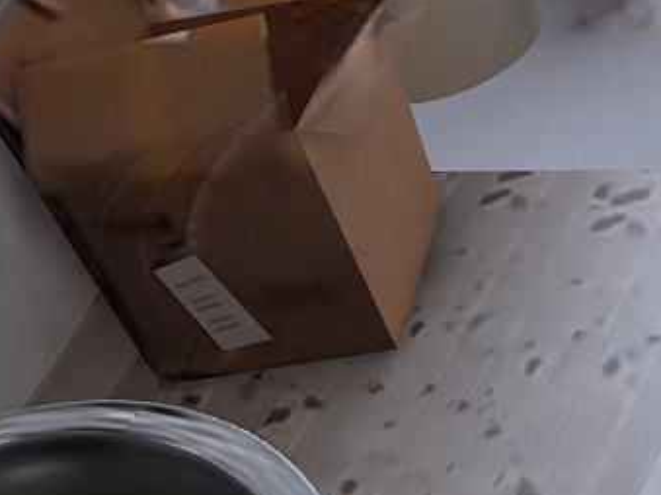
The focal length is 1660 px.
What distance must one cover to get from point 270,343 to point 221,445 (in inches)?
56.05

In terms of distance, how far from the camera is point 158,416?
0.48 metres

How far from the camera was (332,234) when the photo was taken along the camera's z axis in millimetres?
1761

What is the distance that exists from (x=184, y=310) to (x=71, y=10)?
0.36m

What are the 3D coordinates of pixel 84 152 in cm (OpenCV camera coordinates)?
(-25.9, -10.0, 175.6)

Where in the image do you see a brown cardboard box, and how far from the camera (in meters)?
(162, 108), 1.712 meters

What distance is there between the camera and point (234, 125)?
5.579 ft

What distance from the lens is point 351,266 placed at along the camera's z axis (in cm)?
178.3

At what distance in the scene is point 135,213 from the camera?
5.879 ft

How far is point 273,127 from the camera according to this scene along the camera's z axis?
1691 mm

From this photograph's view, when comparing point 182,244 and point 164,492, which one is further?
point 182,244

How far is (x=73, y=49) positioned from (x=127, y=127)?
0.593 ft

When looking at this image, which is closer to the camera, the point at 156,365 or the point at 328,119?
the point at 328,119

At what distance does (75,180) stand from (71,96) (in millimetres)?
92

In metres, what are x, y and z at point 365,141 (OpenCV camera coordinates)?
(0.037, -0.114, 1.809)

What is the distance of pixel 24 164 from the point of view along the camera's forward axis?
1.79m

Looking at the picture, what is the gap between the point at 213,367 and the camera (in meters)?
1.92
